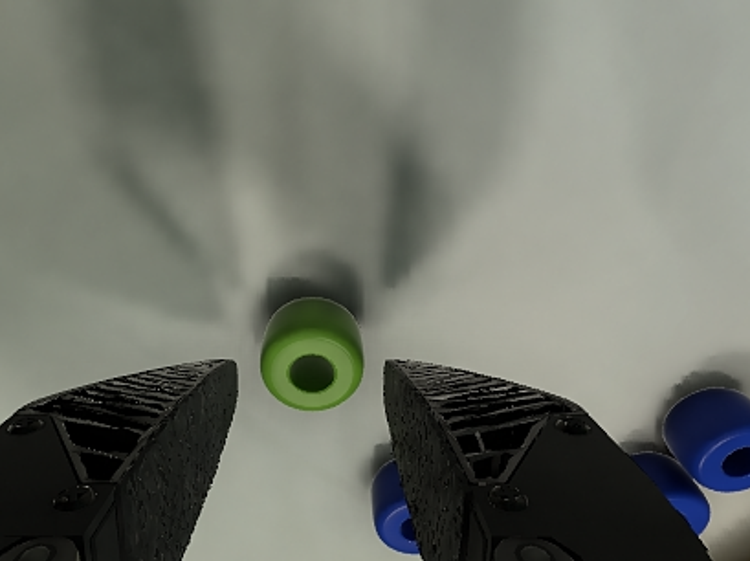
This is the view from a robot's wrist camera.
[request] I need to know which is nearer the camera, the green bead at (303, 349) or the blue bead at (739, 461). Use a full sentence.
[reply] For the green bead at (303, 349) versus the blue bead at (739, 461), closer to the camera is the green bead.
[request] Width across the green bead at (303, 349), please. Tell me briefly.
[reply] The green bead at (303, 349) has a width of 2.6 cm.
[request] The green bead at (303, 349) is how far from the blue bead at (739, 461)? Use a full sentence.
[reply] A straight line from the blue bead at (739, 461) to the green bead at (303, 349) would be 13.7 cm long.
